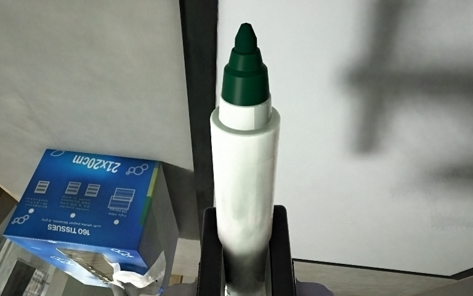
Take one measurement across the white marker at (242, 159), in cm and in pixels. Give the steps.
Actual span ≈ 1.7 cm
Edges: (212, 159), (277, 159)
Apparent span = 277 − 212 = 65 px
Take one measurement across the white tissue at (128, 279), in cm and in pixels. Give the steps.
Actual span ≈ 6.3 cm
Edges: (108, 284), (164, 271)
Apparent span = √((164 − 108)² + (284 − 271)²) = 57 px
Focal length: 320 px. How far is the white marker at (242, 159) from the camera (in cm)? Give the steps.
Distance from the camera = focal length × actual span / apparent span = 320 × 1.7 / 65 = 8.4 cm
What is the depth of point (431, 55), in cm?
17.6
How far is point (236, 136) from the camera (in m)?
0.074
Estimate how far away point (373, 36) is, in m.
0.170
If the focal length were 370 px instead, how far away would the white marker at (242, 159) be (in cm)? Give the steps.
Distance from the camera = focal length × actual span / apparent span = 370 × 1.7 / 65 = 9.7 cm
